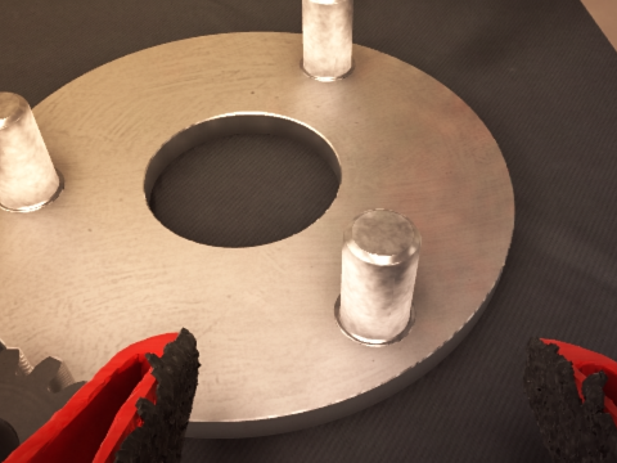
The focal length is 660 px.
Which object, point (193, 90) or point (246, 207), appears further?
point (193, 90)

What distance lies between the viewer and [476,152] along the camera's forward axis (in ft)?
0.57

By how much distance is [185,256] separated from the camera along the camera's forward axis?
0.15 metres

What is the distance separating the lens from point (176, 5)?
24.5 cm

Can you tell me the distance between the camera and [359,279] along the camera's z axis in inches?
4.84

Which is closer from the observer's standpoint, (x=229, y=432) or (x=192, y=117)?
(x=229, y=432)

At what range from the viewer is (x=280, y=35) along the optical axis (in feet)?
0.71

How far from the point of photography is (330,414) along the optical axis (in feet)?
0.43

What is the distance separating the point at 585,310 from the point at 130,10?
0.614 ft

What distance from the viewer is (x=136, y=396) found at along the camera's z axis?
75 mm

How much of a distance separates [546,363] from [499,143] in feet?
0.36

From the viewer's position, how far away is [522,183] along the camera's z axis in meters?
0.18

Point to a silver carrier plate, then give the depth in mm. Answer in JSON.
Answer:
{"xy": [422, 188], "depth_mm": 166}

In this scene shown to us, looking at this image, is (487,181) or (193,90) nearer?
(487,181)

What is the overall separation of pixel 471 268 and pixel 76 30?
0.17 meters

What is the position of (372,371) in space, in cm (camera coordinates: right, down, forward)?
(1.3, 2.8, 13.1)

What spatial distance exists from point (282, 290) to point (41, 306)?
5.2cm

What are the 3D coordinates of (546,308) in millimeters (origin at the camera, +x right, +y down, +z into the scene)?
(55, 17, 150)
